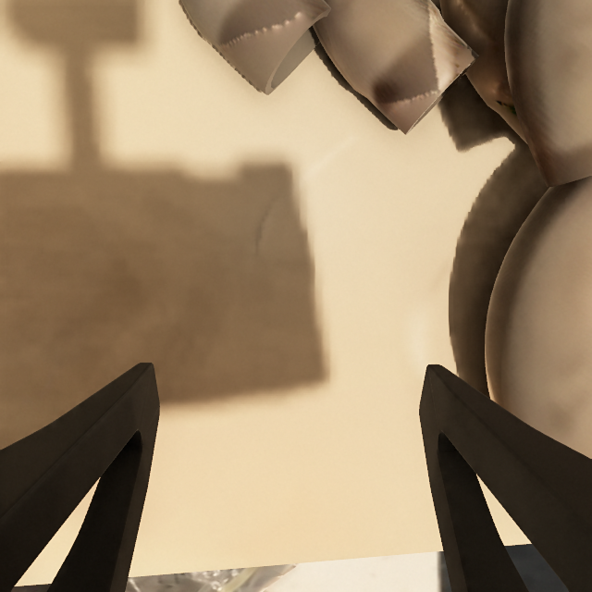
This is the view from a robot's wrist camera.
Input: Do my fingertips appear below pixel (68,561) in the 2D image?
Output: No.
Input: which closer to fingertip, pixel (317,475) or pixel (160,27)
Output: Pixel (317,475), it's closer.
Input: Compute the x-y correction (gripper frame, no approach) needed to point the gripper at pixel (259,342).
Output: It's 1.1 centimetres left and 3.2 centimetres down.
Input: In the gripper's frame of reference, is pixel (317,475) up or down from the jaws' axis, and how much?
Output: Go 7.1 centimetres down.
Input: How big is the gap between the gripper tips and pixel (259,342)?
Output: 6.8 centimetres, roughly.
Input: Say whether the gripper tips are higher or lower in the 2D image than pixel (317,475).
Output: The gripper tips are higher in the 2D image.
